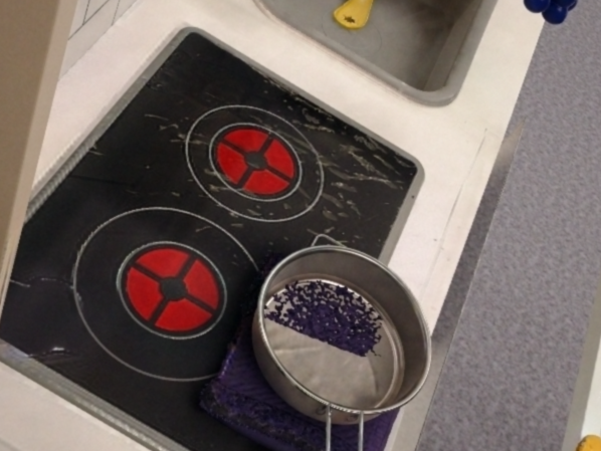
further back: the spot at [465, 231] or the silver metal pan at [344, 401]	The spot at [465, 231].
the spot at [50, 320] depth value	45.9 cm.
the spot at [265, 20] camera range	65.7 cm.
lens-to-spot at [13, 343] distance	44.6 cm.
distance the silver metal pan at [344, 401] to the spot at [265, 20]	30.4 cm.
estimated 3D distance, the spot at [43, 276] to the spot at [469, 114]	35.6 cm.
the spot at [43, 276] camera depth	47.1 cm.
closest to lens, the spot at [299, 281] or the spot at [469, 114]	The spot at [299, 281].
